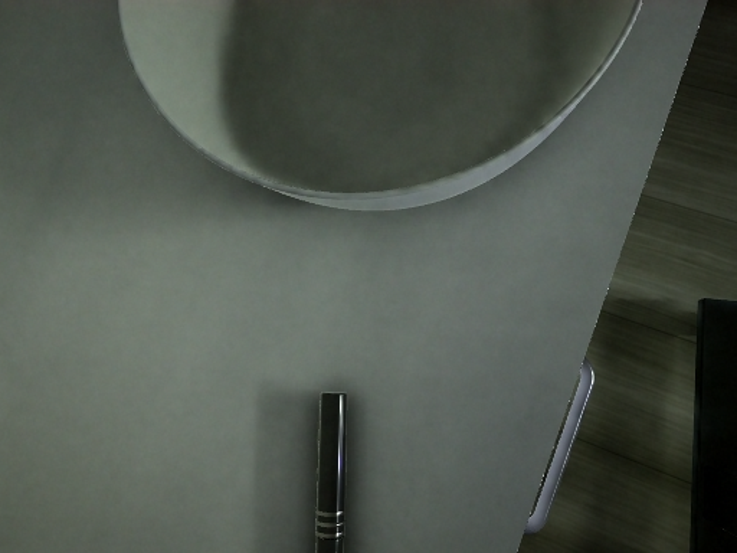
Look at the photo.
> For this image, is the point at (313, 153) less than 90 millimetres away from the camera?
no
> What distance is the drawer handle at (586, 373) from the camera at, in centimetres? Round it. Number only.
32
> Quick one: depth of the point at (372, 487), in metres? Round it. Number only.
0.21
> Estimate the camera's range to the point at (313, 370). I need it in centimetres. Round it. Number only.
22
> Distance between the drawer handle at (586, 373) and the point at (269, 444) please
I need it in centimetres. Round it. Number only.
19
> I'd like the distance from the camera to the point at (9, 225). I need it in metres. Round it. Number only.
0.26
